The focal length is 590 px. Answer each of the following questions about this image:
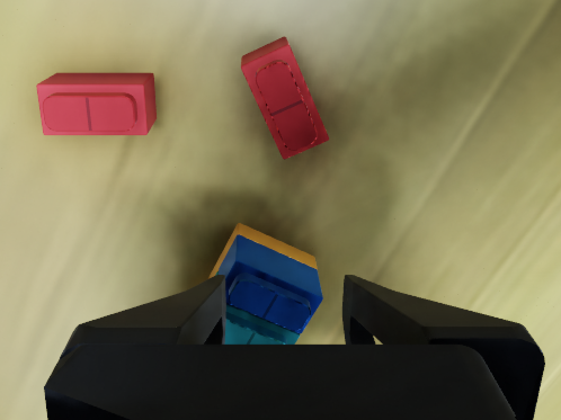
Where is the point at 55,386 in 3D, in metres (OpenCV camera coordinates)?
(-0.034, 0.027, 0.089)

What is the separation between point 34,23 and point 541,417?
246 millimetres

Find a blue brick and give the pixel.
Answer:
(260, 285)

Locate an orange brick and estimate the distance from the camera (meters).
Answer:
[258,238], 0.208 meters

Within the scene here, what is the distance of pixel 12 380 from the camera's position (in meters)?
0.23

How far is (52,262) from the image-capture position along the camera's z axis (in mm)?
214

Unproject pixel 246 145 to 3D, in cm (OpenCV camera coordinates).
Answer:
(-1.2, -2.2, 20.0)

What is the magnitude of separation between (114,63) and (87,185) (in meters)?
0.04

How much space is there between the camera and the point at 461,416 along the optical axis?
8.3 cm

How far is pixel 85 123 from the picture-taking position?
17.1 centimetres

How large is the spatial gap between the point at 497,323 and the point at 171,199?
12.9 cm

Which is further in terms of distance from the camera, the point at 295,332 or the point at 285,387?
the point at 295,332

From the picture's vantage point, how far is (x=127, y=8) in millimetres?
181

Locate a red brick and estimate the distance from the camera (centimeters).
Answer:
(279, 65), 16.7 centimeters

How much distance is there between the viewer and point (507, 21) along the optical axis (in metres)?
0.19

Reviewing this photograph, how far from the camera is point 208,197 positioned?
0.21m

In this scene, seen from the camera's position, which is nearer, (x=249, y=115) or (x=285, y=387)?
(x=285, y=387)

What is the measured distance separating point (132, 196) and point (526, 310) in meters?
0.15

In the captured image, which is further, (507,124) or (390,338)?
(507,124)

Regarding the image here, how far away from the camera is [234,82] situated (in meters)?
0.19
